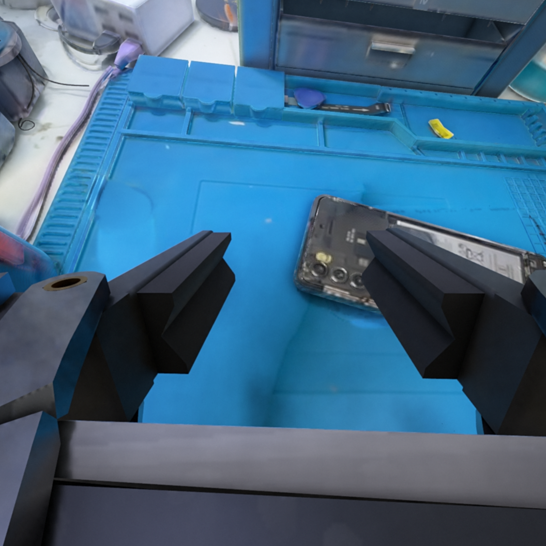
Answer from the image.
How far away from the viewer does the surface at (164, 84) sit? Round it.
20 cm
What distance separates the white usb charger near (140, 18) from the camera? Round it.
20 cm
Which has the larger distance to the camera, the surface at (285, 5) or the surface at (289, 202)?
The surface at (285, 5)
